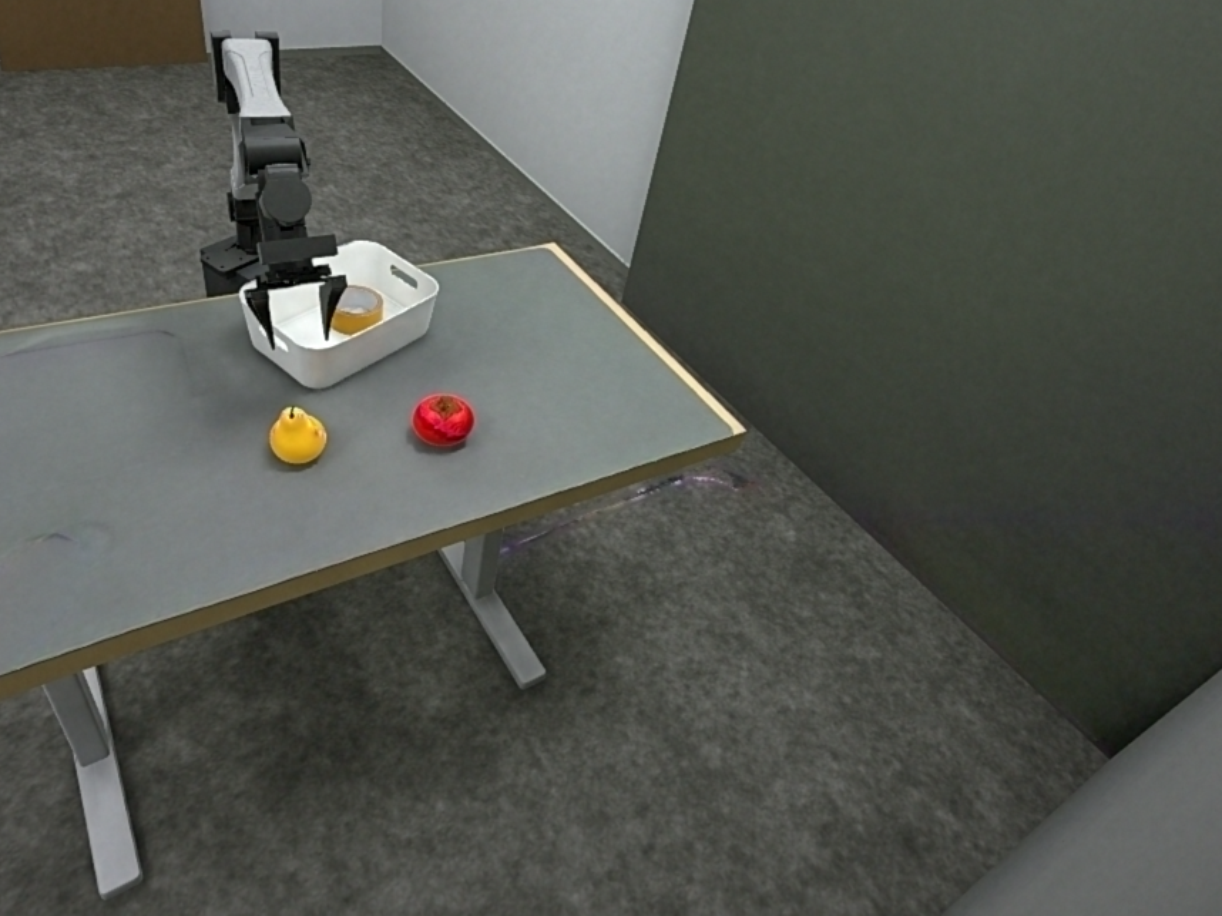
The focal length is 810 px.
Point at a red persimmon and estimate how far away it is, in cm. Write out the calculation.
Pixel: (439, 412)
Edge pixels: (411, 420), (473, 420)
Span in the image = 473 - 411 = 62 px
True span ~ 9.0 cm
Distance from the camera = focal length * true span / span in the image = 810 * 9.0 / 62 = 117.6 cm
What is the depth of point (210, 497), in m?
1.063
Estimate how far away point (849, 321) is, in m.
2.132
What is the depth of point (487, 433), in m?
1.233
